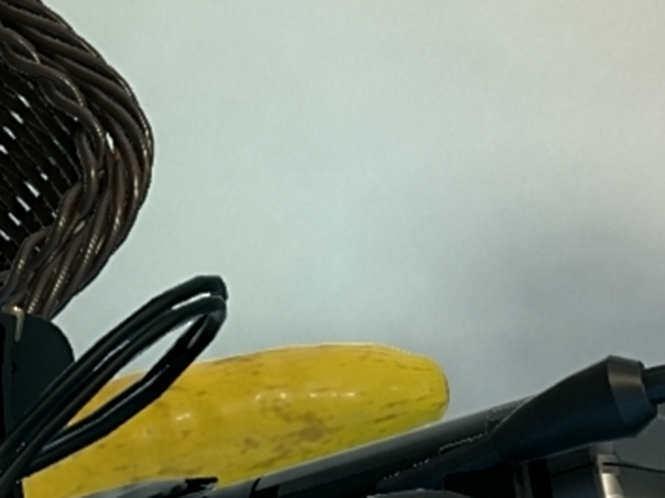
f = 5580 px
Guess how far the point at (x=557, y=81) is from the lens. Report lengths in m. Just the number. 1.42
Is the point at (x=658, y=64) less than 2m away from where the picture was taken? True or false? True.
Let me know the depth of the point at (x=117, y=493). Report lengths in m. Just the number. 0.89
What's the camera's distance to the point at (x=555, y=25) in m? Just the number. 1.43
From where this photo was taken, how far away is the point at (x=238, y=343) in m? Just the number. 1.37
The point at (x=422, y=120) — depth in m? Just the number. 1.41
What distance separates the point at (x=517, y=96) from the camera in m? Just the number. 1.42
